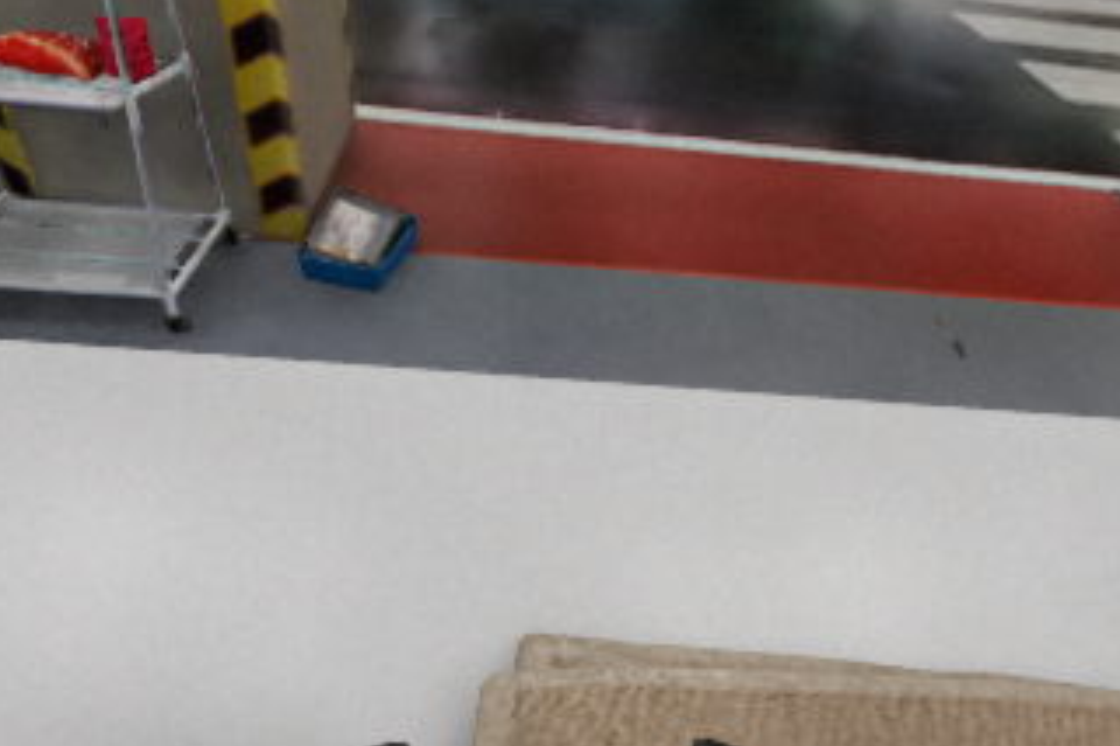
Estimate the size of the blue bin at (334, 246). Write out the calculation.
Physical size ≈ 24.3 cm
Opposite edges: (333, 283), (383, 203)
Apparent size = sqrt((383 - 333)^2 + (283 - 203)^2) = 94 px
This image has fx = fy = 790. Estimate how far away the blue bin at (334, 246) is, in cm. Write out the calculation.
Distance from the camera = focal length * physical size / apparent size = 790 * 24.3 / 94 = 204.2 cm
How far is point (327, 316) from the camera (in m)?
1.848
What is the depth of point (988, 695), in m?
0.336
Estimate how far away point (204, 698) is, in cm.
32.2
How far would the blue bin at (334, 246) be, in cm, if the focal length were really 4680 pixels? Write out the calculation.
Distance from the camera = focal length * physical size / apparent size = 4680 * 24.3 / 94 = 1209.8 cm
